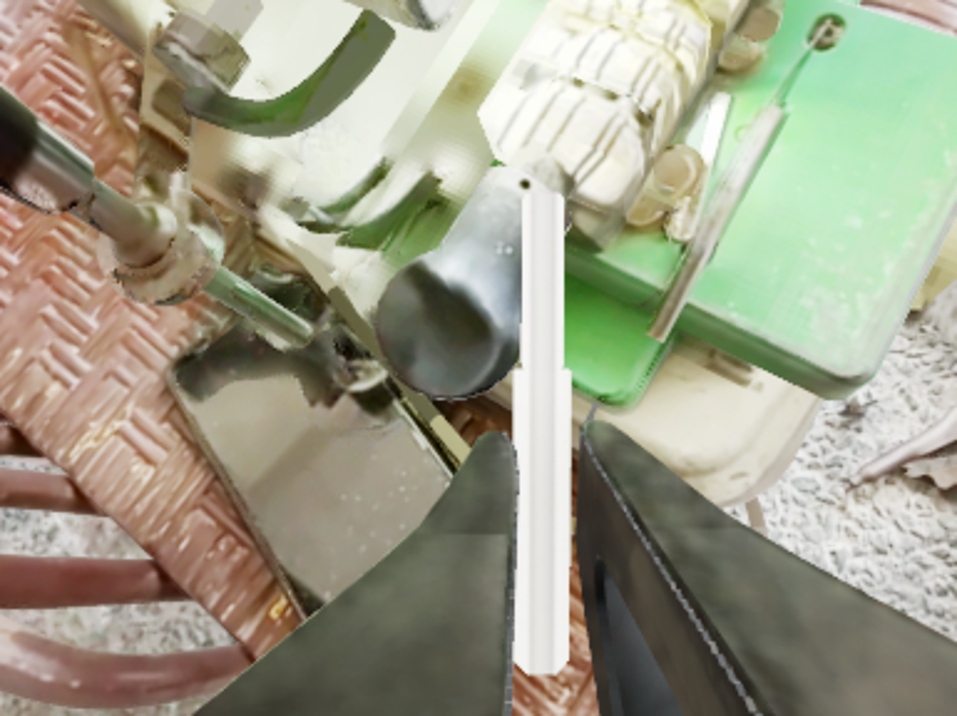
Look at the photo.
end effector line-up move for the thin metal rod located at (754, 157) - 66mm to the right and 12mm up.
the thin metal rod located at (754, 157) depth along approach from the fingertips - 123mm.
